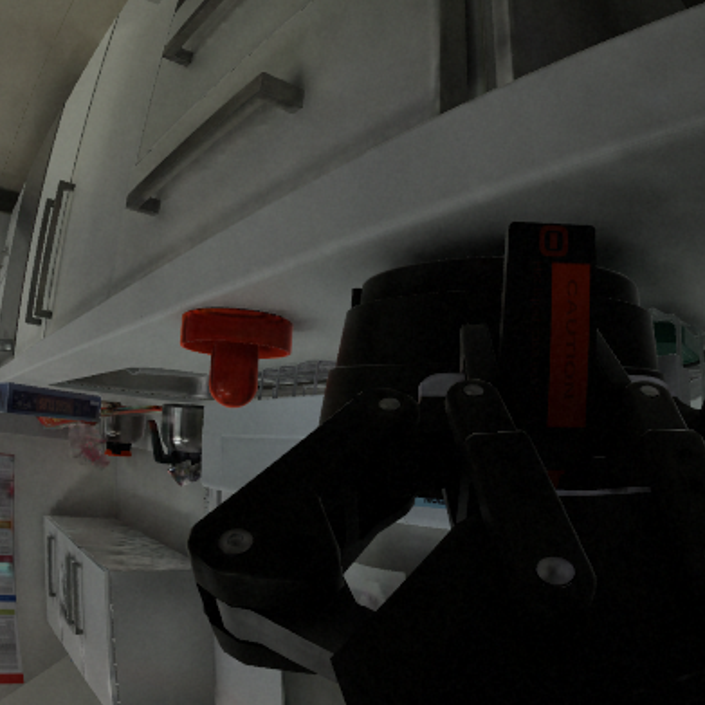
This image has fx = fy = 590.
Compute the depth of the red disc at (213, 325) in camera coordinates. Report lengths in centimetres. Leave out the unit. 35.1
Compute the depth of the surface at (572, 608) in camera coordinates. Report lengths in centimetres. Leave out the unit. 6.8
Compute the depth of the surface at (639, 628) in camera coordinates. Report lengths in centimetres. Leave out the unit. 6.8
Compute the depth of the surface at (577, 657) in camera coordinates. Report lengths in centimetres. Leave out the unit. 6.6
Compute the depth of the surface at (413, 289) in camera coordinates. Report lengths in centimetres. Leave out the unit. 20.7
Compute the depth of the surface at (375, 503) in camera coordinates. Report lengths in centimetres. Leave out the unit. 12.7
